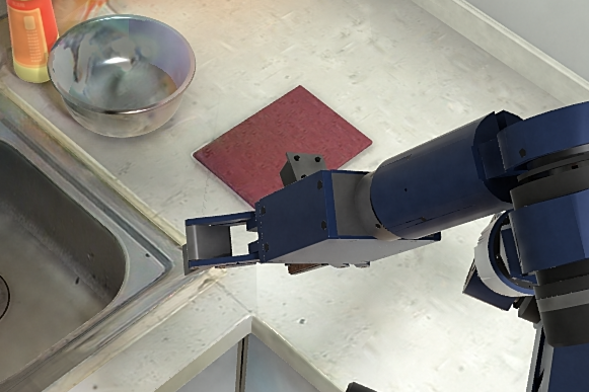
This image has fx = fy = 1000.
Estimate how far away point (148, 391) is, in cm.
107.6
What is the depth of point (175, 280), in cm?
116.3
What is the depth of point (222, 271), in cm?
118.1
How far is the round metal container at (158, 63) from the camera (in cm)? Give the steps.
Real span ~ 17.7 cm
Edge pixels: (55, 40), (180, 103)
Span in pixels = sqrt((180 - 55)**2 + (103 - 40)**2) = 140 px
Distance from the camera = focal length * real span / span in pixels = 1000 * 17.7 / 140 = 126.4 cm
